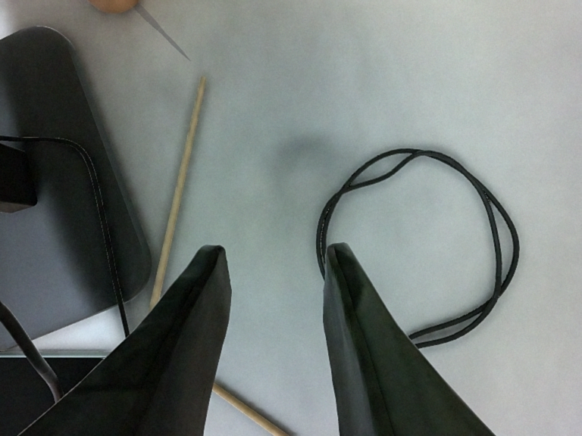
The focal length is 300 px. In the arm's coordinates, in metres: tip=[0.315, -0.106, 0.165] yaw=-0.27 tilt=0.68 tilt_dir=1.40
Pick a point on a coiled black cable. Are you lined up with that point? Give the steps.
Coiled black cable: at (417, 152)
Spot straight below the gripper: (300, 241)
Error right in the image ≈ 0.083 m
Error up in the image ≈ 0.063 m
Image right, in the arm's axes = (cos(yaw), sin(yaw)) = (cos(-0.27), sin(-0.27)) = (0.964, -0.267)
Image up, in the arm's axes = (-sin(yaw), cos(yaw)) = (0.267, 0.964)
Move = error right × image right + error up × image up = 0.083 × (0.964, -0.267) + 0.063 × (0.267, 0.964) = (0.097, 0.039) m
Target = tip + move = (0.315, -0.106) + (0.097, 0.039) = (0.412, -0.067) m
Length of the move = √(0.097² + 0.039²) = 0.105 m
Lined up (within 0.02 m)? 0.105 ≥ 0.02, so no
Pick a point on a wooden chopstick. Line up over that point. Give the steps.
Wooden chopstick: at (188, 144)
Spot straight below the gripper: (300, 241)
Error right in the image ≈ -0.084 m
Error up in the image ≈ 0.074 m
Image right, in the arm's axes = (cos(yaw), sin(yaw)) = (cos(-0.27), sin(-0.27)) = (0.964, -0.267)
Image up, in the arm's axes = (-sin(yaw), cos(yaw)) = (0.267, 0.964)
Move = error right × image right + error up × image up = -0.084 × (0.964, -0.267) + 0.074 × (0.267, 0.964) = (-0.061, 0.094) m
Target = tip + move = (0.315, -0.106) + (-0.061, 0.094) = (0.254, -0.012) m
Length of the move = √((-0.061)² + 0.094²) = 0.112 m
Already lined up (within 0.02 m)? 0.112 ≥ 0.02, so no
